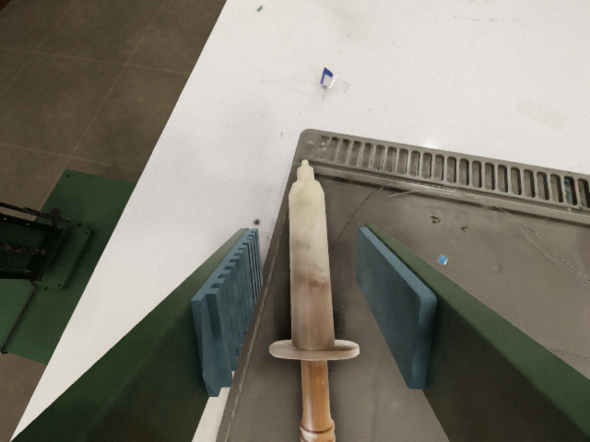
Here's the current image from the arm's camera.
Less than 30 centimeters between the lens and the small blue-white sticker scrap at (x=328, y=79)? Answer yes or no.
Yes.

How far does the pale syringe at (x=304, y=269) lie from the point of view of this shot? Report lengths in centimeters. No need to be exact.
9 centimeters.

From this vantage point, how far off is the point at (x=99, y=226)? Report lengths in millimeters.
643 millimeters.

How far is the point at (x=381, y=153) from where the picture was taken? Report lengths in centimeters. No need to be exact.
12 centimeters.

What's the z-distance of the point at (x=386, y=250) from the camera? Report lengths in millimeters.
60 millimeters.

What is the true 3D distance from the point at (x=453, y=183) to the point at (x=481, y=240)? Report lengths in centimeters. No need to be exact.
3 centimeters.

